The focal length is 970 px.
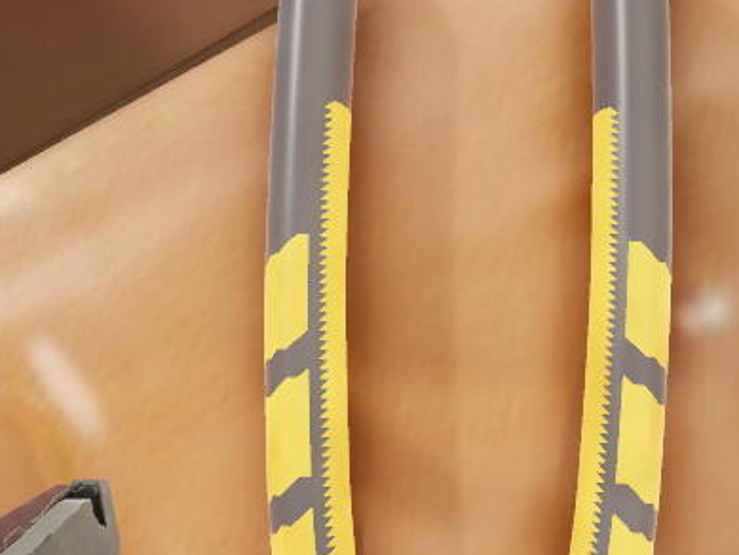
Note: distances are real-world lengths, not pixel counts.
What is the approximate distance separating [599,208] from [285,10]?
0.06 m

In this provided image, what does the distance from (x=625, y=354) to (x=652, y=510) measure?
0.075 feet

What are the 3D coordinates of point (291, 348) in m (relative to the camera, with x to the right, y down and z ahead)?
(-0.011, 0.010, 0.144)

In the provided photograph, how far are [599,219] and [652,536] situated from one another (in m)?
0.05

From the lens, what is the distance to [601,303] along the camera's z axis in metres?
0.14

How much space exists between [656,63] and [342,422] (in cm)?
7.2

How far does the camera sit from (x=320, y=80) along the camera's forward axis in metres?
0.15

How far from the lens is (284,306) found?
0.476 feet

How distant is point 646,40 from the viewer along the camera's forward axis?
0.14 metres

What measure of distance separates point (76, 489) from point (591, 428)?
0.07 meters

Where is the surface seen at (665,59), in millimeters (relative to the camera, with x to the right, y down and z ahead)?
(46, -34, 147)

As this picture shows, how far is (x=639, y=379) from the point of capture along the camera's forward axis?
0.14 meters

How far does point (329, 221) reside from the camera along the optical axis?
148 mm

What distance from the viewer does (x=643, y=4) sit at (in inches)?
5.73

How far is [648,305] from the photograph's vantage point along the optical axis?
13.9 centimetres

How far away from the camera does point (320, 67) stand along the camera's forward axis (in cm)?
15.0

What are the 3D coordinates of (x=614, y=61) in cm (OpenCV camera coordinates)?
(3.7, -3.3, 14.6)
